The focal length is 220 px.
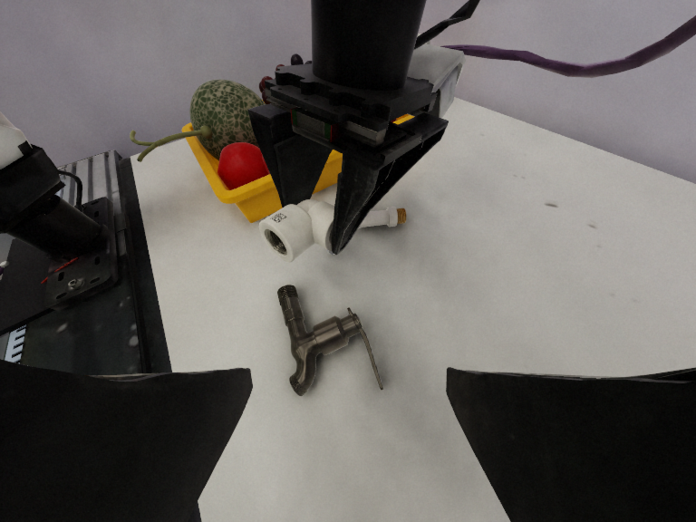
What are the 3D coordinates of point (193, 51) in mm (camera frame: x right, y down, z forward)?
(-325, -441, 467)

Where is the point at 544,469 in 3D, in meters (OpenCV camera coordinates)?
(0.044, 0.047, 0.050)

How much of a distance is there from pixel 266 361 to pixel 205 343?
2.85 inches

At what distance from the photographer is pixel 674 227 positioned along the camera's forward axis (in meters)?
0.279

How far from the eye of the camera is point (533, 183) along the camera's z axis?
34.1 cm

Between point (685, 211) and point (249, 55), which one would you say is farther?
point (249, 55)

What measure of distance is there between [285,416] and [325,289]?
0.411 ft

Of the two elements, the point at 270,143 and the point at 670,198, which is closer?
the point at 270,143

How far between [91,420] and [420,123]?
19.0 cm

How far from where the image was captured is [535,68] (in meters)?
0.403

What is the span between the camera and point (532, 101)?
42.9 centimetres

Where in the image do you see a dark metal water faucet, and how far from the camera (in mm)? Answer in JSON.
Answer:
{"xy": [337, 333], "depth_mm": 199}

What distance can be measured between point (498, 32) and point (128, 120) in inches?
30.36

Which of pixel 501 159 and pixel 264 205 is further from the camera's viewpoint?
pixel 501 159

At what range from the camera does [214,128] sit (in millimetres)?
316

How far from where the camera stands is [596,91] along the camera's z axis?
35.9cm

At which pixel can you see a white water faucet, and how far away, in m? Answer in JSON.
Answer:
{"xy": [392, 212], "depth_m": 0.289}

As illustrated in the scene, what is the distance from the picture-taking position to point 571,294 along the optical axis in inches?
9.41

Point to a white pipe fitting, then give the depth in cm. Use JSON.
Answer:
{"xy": [304, 226], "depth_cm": 16.1}

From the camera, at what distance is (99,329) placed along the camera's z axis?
0.827ft
